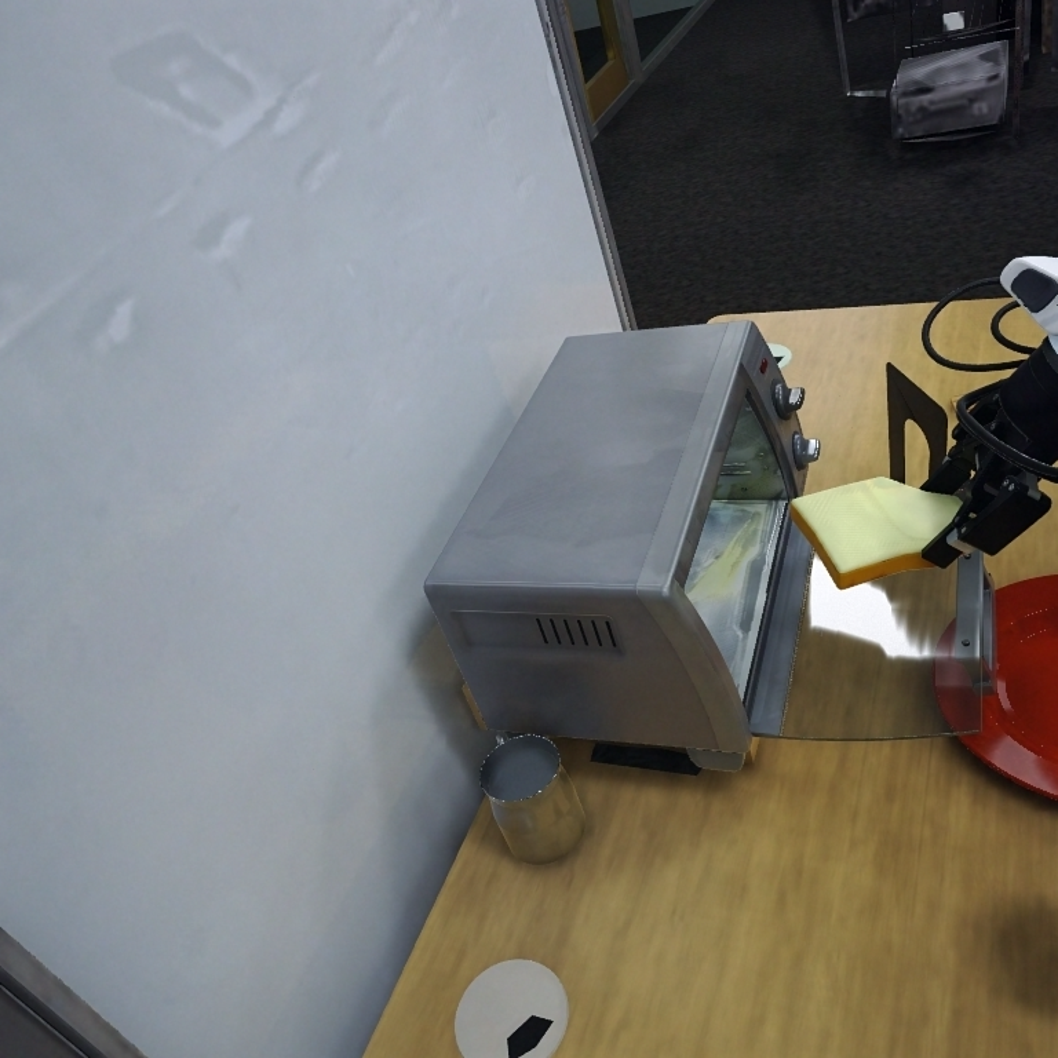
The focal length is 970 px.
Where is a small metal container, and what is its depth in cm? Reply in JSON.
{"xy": [525, 810], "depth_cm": 77.8}
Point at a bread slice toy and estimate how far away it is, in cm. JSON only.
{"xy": [875, 533], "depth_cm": 75.8}
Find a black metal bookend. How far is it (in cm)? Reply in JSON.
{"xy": [933, 418], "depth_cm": 92.7}
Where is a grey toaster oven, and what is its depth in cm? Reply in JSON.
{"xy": [604, 566], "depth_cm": 71.3}
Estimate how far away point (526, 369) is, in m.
1.053
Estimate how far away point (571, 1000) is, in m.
0.720
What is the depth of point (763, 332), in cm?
142.0
